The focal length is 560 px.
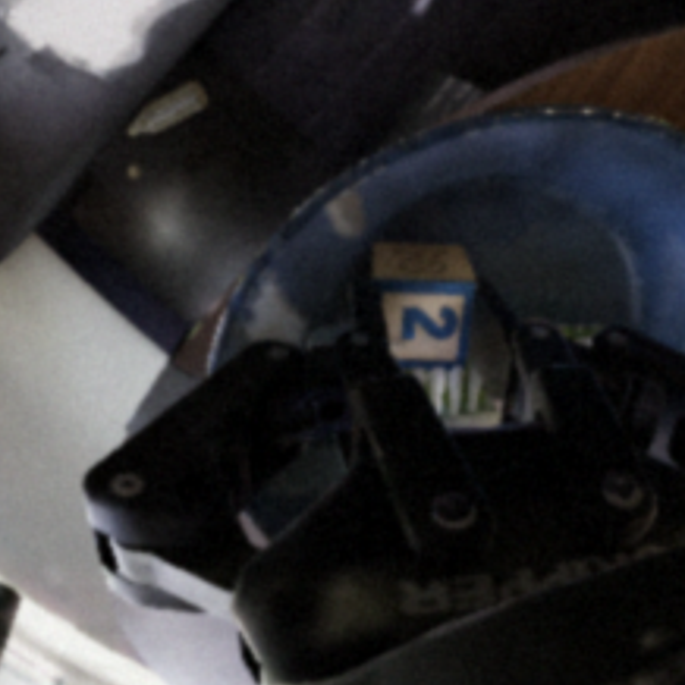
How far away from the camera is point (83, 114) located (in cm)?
83.5

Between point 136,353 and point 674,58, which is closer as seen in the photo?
point 674,58

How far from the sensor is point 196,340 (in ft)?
0.71

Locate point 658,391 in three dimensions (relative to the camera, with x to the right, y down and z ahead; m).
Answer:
(0.074, 0.016, 0.121)

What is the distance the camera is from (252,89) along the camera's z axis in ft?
3.75

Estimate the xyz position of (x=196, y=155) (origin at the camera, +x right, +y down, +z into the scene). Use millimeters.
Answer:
(-346, -428, 1229)

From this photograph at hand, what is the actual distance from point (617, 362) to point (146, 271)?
1.41 m

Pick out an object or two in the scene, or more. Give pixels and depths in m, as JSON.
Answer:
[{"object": "number cube", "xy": [422, 331], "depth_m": 0.165}]

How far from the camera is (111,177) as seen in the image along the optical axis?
4.161ft

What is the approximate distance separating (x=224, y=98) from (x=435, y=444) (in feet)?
4.07

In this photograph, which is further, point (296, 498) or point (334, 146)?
point (334, 146)

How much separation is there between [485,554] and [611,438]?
0.096ft

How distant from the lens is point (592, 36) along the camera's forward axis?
1035 mm

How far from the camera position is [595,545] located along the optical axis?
7.3 centimetres

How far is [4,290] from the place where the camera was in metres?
1.02

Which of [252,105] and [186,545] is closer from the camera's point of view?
[186,545]

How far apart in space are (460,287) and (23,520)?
2.899 ft

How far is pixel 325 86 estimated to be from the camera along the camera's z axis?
1.13 meters
